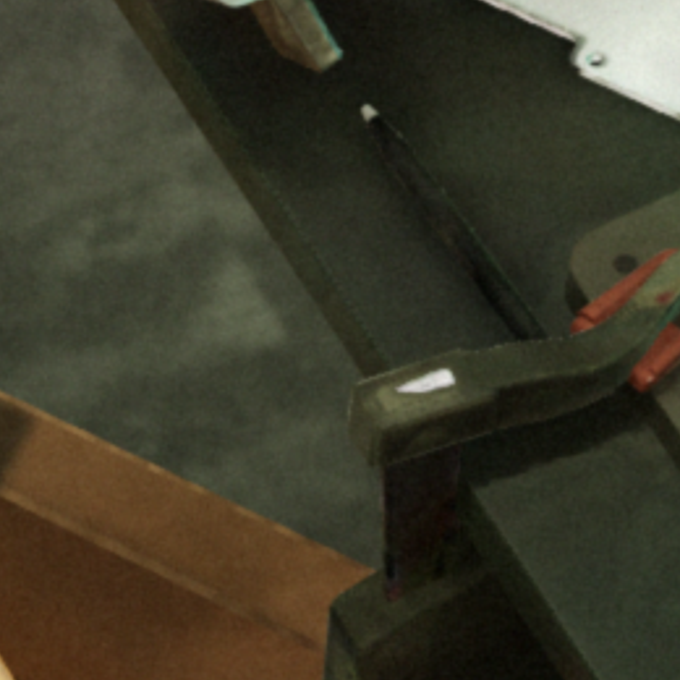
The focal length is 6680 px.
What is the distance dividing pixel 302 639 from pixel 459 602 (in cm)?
65.5

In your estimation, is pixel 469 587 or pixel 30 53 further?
pixel 30 53

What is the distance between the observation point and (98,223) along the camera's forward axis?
8.386ft

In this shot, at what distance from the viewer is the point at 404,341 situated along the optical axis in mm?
1593

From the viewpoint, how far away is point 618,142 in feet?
5.332

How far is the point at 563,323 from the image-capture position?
1595mm

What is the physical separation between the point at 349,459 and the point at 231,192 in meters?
0.131

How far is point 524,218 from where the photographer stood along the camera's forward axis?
1613mm

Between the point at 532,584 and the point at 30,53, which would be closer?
the point at 532,584

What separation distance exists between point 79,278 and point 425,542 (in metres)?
0.960

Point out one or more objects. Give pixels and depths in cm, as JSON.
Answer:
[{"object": "stylus", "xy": [495, 283], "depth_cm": 159.3}]

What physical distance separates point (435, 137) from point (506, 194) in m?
0.024

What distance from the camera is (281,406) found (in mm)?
2507

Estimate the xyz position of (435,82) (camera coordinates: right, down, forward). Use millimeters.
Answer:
(23, -63, 1636)

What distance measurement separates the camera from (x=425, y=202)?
5.276ft

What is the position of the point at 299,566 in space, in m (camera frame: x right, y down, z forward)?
(-0.014, 0.076, 2.252)

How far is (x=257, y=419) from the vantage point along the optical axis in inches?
98.58

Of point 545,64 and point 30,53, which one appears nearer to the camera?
point 545,64
